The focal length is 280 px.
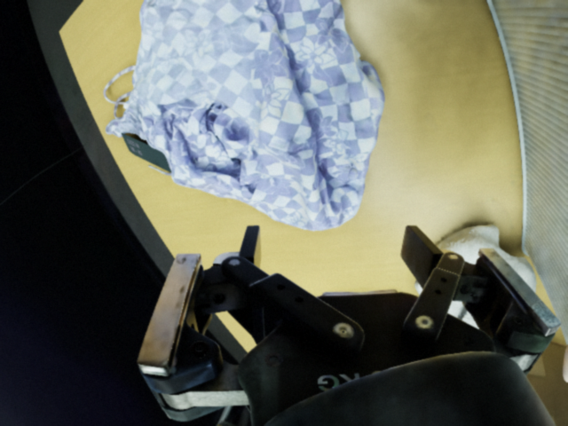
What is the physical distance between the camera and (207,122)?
257 millimetres

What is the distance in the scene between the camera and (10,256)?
38.85 inches

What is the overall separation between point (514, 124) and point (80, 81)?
56.3 cm

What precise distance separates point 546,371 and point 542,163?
0.418 m

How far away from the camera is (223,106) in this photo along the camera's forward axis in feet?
0.808

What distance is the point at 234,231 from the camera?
1.300 feet

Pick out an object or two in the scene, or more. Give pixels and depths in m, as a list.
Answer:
- checkered cloth (236,75): 0.196 m

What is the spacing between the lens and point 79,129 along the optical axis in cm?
141.0

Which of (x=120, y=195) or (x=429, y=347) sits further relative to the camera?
(x=120, y=195)

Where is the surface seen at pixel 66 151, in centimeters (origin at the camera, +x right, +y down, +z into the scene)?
(-138.6, -39.3, 137.5)

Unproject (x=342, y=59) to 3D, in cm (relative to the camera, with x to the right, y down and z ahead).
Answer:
(4.2, -11.1, 17.9)

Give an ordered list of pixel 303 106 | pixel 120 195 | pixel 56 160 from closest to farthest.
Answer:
pixel 303 106
pixel 56 160
pixel 120 195

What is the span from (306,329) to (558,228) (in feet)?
0.845

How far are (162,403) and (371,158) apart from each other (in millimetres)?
270

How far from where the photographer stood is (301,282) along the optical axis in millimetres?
421

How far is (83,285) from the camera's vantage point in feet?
4.627

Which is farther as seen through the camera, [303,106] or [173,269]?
[303,106]

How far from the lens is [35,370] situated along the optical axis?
95.6cm
